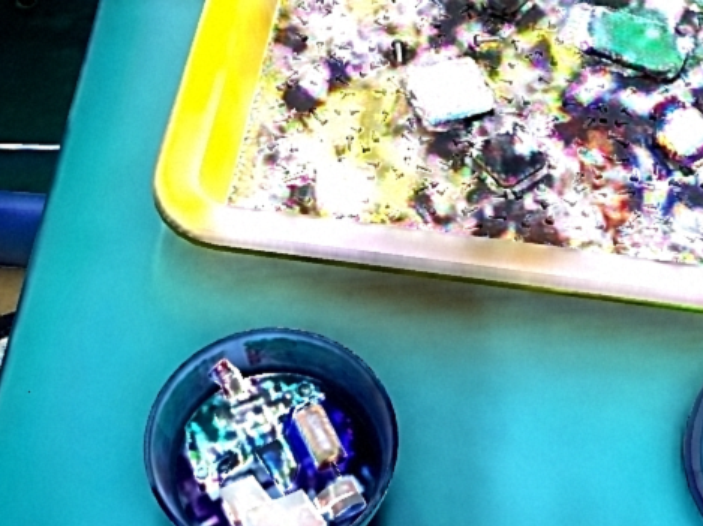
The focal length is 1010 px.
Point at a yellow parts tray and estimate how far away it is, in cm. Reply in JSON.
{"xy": [218, 48], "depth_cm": 31.1}
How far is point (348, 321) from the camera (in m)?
0.298
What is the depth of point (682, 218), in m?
0.307
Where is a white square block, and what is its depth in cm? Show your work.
Location: (460, 81)
Edge pixels: (418, 100), (485, 80)
Apparent size = √((485 − 418)² + (100 − 80)²) = 70 px
True size ≈ 2.3 cm
Distance from the camera = focal length × true size ÷ apparent size = 1010 × 2.3 ÷ 70 = 33.2 cm
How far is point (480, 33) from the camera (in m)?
0.343
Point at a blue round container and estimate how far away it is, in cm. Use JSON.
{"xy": [236, 433], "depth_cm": 26.4}
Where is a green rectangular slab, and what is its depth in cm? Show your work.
Location: (600, 41)
Edge pixels: (579, 25), (684, 58)
Apparent size = √((684 − 579)² + (58 − 25)²) = 110 px
True size ≈ 3.6 cm
Distance from the camera = focal length × true size ÷ apparent size = 1010 × 3.6 ÷ 110 = 33.1 cm
